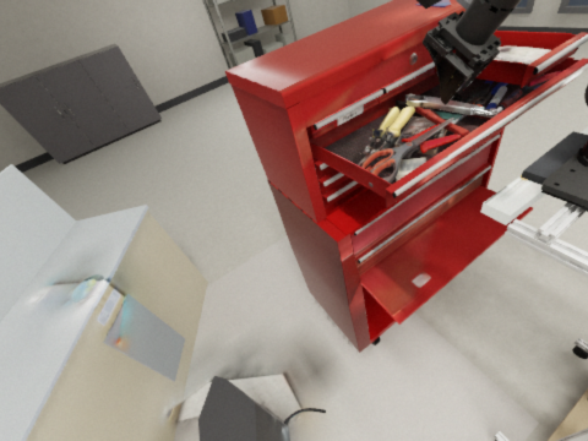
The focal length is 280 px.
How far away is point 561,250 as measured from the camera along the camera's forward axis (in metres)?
0.349

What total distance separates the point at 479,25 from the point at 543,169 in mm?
239

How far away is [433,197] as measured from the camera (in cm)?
76.0

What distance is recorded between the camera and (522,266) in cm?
120.4

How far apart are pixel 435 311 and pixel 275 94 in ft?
3.674

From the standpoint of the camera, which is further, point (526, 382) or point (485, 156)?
point (526, 382)

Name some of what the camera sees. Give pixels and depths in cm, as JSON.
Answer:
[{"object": "silver box cutter", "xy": [493, 112], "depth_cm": 48.3}, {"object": "open bottom red drawer", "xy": [419, 277], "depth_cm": 71.7}]

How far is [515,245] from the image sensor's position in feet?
4.208

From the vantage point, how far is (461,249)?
2.438ft

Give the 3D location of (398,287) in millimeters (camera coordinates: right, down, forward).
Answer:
(272, 174, 713)

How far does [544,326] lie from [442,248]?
0.686 m

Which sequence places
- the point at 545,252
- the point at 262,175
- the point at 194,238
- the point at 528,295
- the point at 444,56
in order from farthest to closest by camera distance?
the point at 262,175 → the point at 194,238 → the point at 528,295 → the point at 444,56 → the point at 545,252

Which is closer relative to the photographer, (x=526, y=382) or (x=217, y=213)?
(x=526, y=382)

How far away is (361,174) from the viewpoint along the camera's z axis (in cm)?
46.7

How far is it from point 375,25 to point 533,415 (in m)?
1.239

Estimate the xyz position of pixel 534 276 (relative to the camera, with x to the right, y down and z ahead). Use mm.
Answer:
(1042, 241, 1161)

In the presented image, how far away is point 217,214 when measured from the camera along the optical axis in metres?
2.039

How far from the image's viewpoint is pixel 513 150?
1.742 meters
